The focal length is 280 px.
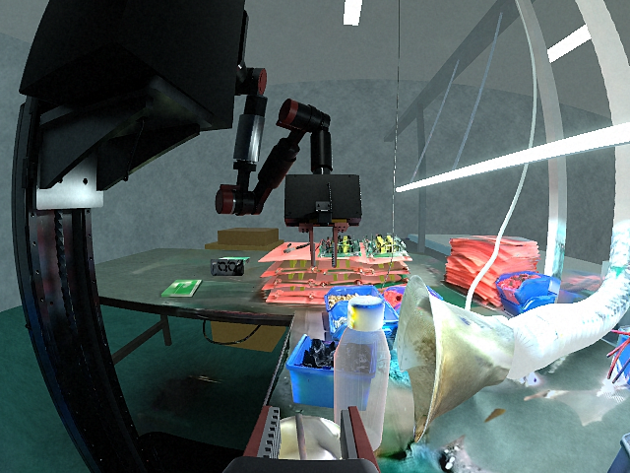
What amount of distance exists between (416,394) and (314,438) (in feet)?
0.498

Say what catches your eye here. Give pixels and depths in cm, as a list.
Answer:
- green notebook [179, 288]: 86.6 cm
- fume extractor hood [432, 361]: 37.6 cm

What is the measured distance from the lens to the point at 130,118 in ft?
0.757

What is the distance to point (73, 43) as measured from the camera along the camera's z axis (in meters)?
0.143

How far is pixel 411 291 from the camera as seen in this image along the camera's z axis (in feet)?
1.243

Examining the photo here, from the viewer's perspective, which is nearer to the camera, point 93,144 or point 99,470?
point 93,144

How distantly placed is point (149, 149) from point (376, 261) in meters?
0.632

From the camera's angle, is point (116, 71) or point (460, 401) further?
point (460, 401)

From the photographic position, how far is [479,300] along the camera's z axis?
0.716 meters

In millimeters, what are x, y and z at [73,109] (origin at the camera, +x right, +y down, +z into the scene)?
(-274, -143, 216)

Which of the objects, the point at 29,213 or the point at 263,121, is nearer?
the point at 29,213

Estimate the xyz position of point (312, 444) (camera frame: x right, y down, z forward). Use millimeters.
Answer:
(-2, 212, 235)

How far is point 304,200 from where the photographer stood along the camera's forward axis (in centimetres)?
50.9

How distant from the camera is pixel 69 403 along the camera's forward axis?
10.86 inches

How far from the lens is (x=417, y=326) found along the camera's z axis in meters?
0.397

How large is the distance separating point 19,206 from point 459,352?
594mm

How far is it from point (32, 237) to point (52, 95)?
0.657ft

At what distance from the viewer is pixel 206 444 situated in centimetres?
64.6
